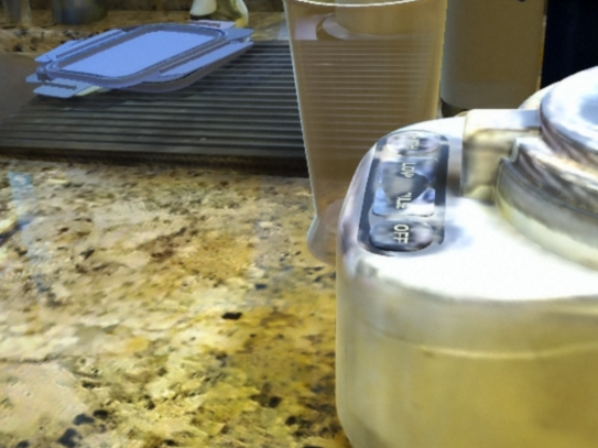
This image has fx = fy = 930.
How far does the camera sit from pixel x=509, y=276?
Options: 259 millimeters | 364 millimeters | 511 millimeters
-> 364 millimeters
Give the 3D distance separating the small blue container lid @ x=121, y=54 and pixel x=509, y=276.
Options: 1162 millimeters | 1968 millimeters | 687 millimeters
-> 687 millimeters
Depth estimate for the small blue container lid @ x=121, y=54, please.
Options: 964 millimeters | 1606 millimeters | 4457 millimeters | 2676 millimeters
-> 964 millimeters
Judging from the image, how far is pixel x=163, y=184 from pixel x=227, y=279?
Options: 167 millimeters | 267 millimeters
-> 167 millimeters
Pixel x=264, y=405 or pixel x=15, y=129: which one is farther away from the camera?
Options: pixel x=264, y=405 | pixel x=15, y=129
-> pixel x=15, y=129
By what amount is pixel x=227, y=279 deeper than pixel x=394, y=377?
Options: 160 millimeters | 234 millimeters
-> 234 millimeters
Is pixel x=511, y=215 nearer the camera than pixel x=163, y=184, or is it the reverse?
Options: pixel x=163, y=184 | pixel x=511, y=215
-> pixel x=511, y=215
